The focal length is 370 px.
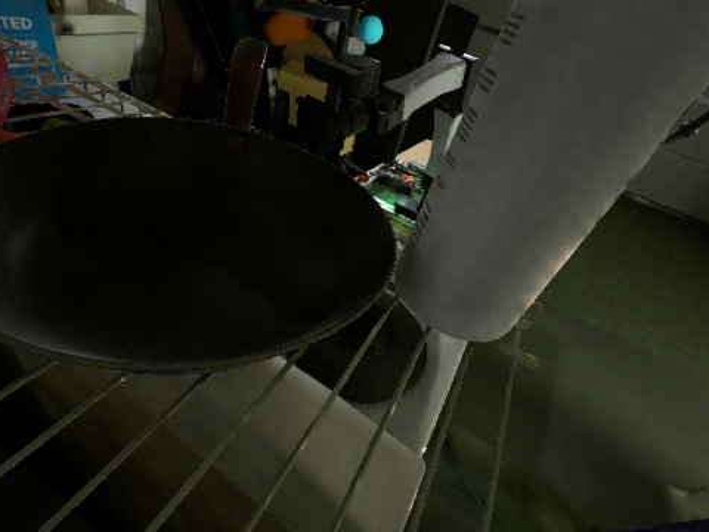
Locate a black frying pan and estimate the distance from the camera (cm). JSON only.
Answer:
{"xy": [79, 251], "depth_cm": 18.7}

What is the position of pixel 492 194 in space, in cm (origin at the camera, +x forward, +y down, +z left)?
(16.2, -3.1, -5.9)

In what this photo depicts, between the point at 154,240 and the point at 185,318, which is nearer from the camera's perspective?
the point at 185,318

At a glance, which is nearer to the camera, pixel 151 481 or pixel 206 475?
pixel 206 475

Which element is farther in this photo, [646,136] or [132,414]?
[132,414]

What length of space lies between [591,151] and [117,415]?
2.044 feet

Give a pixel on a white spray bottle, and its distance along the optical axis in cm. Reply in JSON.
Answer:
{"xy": [517, 210], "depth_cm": 16.0}

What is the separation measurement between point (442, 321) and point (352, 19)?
964mm

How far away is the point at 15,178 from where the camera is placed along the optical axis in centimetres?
18.1

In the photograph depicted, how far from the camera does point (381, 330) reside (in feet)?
1.99

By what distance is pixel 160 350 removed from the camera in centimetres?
15.4

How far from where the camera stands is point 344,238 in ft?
0.78

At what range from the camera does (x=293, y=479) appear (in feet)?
1.08

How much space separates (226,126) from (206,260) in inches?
4.51

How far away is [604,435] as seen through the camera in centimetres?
171.1

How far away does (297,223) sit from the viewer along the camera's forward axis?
255 mm

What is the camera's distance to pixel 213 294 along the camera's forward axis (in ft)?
0.61

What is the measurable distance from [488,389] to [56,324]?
1.84 meters

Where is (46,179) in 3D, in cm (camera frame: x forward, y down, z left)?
(19.6, -4.7, 16.5)
